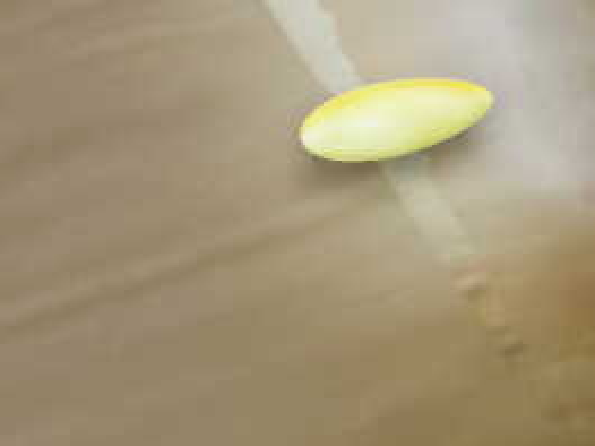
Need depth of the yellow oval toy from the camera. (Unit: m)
0.379

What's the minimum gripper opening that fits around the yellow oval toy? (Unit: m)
0.021

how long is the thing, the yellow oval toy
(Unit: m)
0.059

